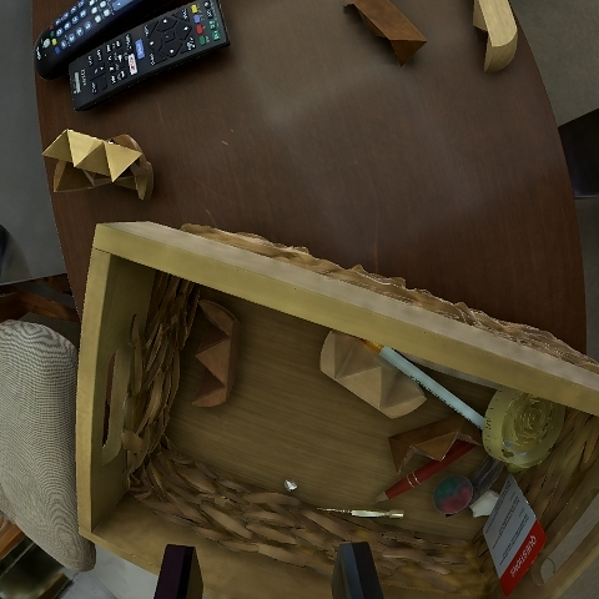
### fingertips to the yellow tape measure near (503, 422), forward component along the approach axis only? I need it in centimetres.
About 10.2 centimetres, forward only.

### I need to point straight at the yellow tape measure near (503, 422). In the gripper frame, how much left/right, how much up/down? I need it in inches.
Move the gripper 5.7 inches to the right and 1.3 inches down.

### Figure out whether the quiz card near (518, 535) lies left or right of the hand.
Right.

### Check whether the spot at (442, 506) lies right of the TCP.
Yes

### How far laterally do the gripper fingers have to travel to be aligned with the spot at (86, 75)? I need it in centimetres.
Looks like 13.4 centimetres to the left.

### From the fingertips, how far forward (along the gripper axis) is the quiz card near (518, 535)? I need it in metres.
Approximately 0.068 metres.

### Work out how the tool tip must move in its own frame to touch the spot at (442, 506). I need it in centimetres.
The hand-frame displacement from the fingertips to the spot at (442, 506) is 12.9 centimetres to the right, 11.4 centimetres down and 11.5 centimetres forward.

